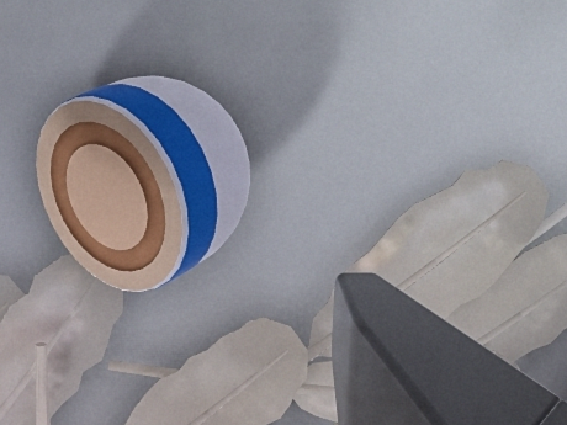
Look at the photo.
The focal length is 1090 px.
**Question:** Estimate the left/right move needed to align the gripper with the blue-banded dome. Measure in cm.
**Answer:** right 0.4 cm

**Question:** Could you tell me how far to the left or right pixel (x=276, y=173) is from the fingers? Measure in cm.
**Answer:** right 2.0 cm

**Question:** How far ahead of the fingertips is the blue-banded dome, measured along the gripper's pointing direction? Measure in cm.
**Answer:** 2.1 cm

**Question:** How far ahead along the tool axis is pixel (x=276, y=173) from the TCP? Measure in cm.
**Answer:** 5.0 cm

